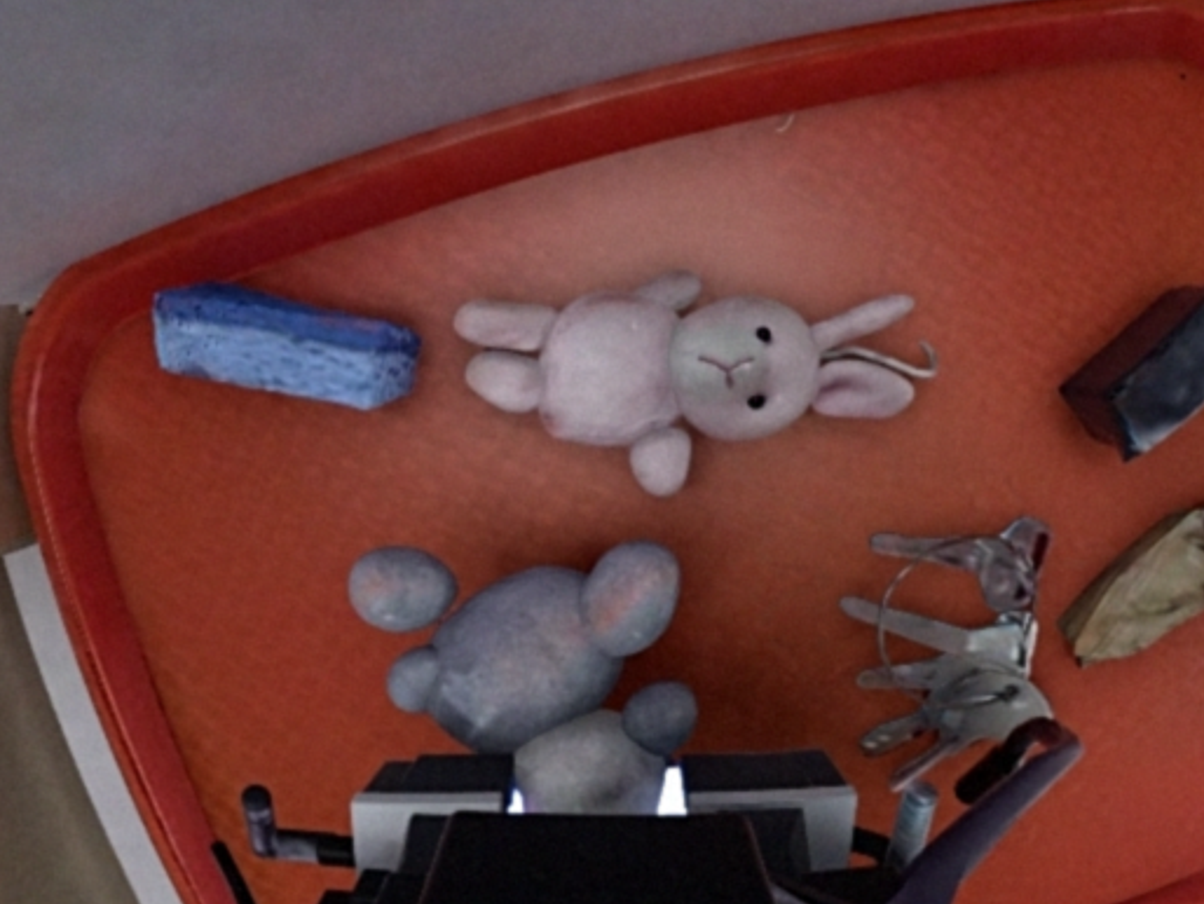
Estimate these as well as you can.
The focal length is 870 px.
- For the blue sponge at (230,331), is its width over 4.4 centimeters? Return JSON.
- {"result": false}
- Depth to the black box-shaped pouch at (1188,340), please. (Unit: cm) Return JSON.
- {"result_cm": 17.2}
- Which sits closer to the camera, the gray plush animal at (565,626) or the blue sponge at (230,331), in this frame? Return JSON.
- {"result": "gray plush animal"}
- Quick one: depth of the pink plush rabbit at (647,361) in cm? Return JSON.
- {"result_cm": 20.0}
